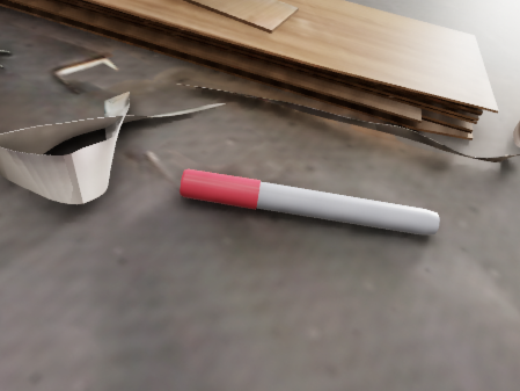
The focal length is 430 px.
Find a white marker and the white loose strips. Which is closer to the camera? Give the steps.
White marker: at (364, 217), depth ≈ 24.2 cm
White loose strips: at (80, 173), depth ≈ 21.4 cm
Depths: 21.4 < 24.2
Closer to the camera: white loose strips
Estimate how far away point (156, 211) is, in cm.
23.5
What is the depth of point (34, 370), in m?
0.167
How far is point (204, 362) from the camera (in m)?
0.179
